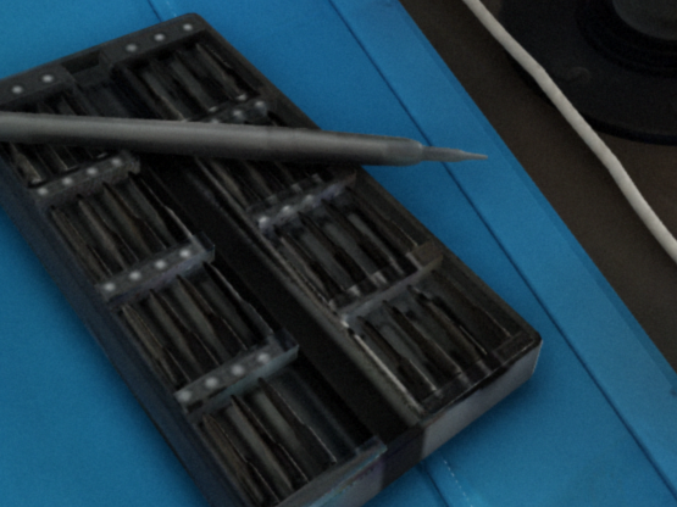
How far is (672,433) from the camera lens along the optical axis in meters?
0.347

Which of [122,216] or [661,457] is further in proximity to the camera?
[122,216]

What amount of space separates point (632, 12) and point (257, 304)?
0.500ft

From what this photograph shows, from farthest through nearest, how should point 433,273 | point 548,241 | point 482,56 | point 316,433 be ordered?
point 482,56
point 548,241
point 433,273
point 316,433

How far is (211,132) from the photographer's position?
0.378 m

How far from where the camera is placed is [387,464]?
1.068ft

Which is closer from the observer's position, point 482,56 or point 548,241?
point 548,241

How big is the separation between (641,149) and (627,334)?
0.233 ft

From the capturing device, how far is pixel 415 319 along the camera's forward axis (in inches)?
13.98

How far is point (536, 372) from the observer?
0.360 m

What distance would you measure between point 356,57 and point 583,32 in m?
0.068

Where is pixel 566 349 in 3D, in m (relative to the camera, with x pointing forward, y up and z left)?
(0.365, -0.024, -0.056)

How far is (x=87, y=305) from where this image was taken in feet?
1.160

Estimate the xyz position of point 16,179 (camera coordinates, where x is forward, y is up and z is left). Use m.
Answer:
(0.374, 0.018, 0.081)

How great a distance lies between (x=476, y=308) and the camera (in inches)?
13.85

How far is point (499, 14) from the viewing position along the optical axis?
1.469ft
